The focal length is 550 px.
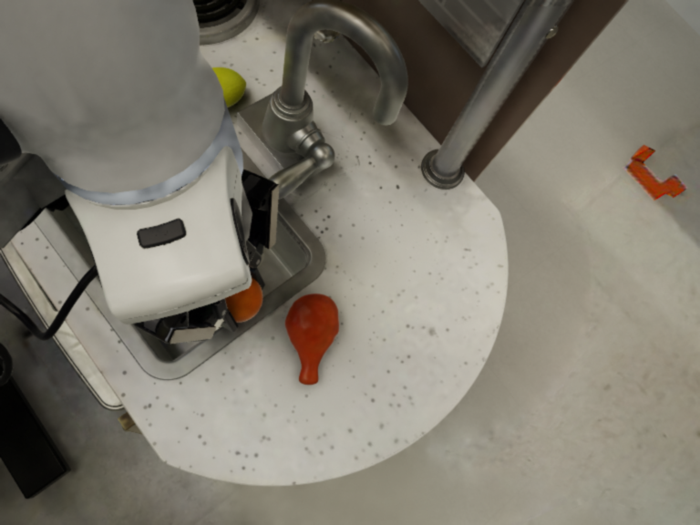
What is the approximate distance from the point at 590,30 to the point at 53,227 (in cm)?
44.5

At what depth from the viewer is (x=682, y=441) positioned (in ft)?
3.64

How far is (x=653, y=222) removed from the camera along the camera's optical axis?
128.1 centimetres

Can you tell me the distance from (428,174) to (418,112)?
7.0 cm

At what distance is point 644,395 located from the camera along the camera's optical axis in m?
1.13

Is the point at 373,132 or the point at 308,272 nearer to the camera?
the point at 308,272

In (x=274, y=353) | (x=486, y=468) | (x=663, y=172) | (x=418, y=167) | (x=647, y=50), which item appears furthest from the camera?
(x=647, y=50)

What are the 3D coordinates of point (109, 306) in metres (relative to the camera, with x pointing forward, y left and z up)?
(0.245, 0.106, -0.020)

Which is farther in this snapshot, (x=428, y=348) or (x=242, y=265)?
(x=428, y=348)

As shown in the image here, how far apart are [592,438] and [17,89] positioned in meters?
1.14

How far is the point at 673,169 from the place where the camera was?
134.3 cm

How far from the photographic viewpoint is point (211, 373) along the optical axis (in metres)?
0.46

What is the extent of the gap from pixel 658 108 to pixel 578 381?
0.76m

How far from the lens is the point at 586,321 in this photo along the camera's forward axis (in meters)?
1.17

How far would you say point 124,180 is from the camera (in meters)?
0.23

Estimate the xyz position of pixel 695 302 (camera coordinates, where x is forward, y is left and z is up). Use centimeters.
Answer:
(122.7, -76.8, -8.8)

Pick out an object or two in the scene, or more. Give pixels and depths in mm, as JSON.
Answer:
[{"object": "reddish-orange drumstick", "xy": [307, 321], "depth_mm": 455}, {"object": "tap spout", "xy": [347, 25], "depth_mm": 361}, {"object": "tap lever", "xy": [319, 159], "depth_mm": 489}]

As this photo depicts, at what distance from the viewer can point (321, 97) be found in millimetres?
566
